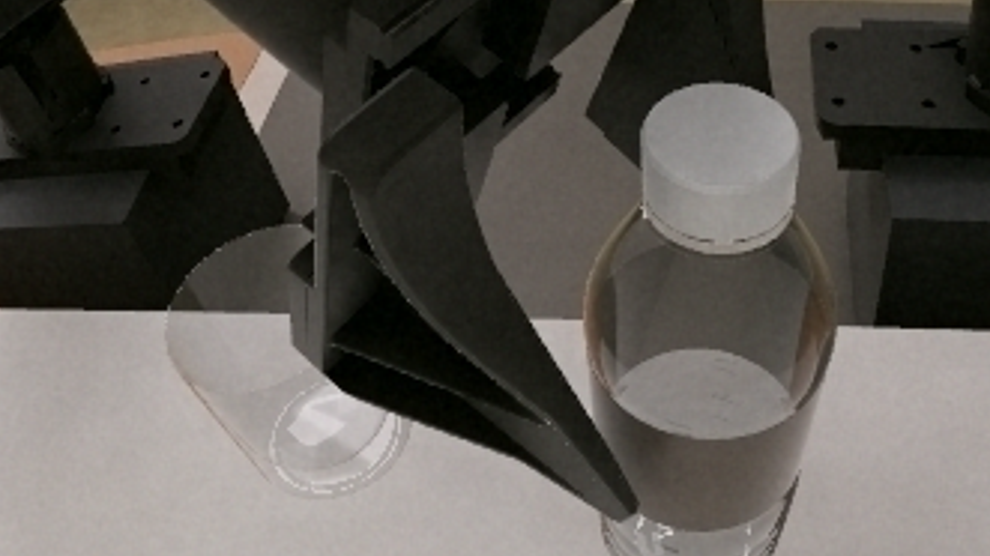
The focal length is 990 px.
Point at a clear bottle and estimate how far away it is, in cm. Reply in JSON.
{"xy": [713, 393], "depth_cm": 19.2}
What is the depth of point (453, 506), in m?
0.339
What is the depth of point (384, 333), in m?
0.209
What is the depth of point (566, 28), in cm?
20.1
